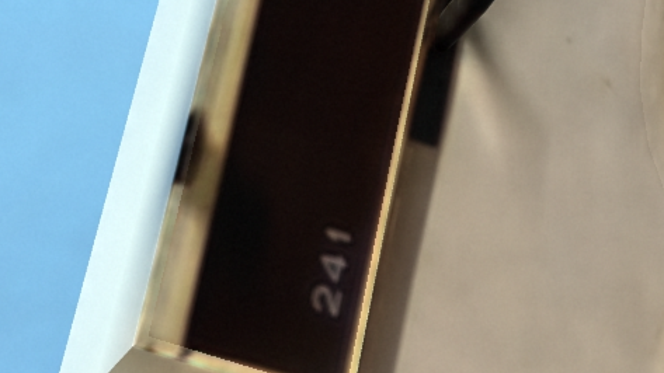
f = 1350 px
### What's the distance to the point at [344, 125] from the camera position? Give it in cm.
around 16.8 centimetres

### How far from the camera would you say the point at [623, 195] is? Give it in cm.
around 18.7 centimetres

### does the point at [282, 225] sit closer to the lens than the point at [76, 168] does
yep

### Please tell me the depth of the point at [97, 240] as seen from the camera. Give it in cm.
around 23.3 centimetres

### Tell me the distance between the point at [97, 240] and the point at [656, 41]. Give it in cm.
around 9.9 centimetres

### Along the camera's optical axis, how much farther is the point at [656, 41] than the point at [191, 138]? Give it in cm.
around 3.7 centimetres

